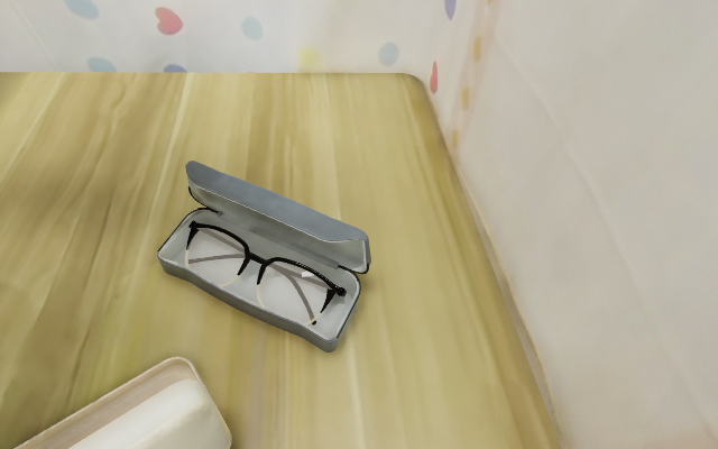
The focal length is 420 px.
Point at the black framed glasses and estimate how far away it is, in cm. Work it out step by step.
Location: (209, 243)
Opposite edges: (187, 242), (327, 305)
Size in pixels = √((327 − 187)² + (305 − 242)²) = 154 px
Physical size ≈ 13.0 cm
Distance = focal length × physical size / size in pixels = 420 × 13.0 / 154 = 35.5 cm
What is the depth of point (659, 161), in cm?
20.0
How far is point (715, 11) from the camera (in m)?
0.165
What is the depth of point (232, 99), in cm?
51.1
